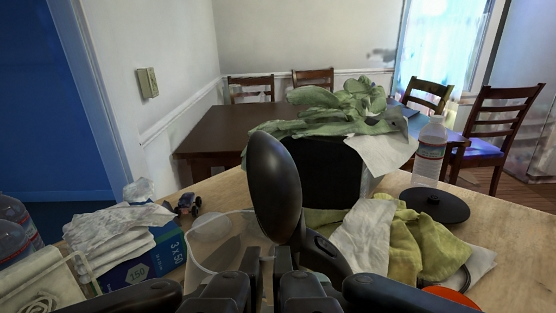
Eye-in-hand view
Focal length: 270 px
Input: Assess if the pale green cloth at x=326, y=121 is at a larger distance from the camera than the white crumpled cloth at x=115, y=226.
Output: yep
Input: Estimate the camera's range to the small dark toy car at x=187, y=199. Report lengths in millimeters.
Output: 638 mm
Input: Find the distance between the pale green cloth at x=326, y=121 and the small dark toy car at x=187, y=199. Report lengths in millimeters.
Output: 373 mm
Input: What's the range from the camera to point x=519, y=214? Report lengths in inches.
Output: 23.8 in
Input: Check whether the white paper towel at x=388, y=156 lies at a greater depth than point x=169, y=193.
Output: nope
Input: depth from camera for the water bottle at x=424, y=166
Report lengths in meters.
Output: 0.672 m
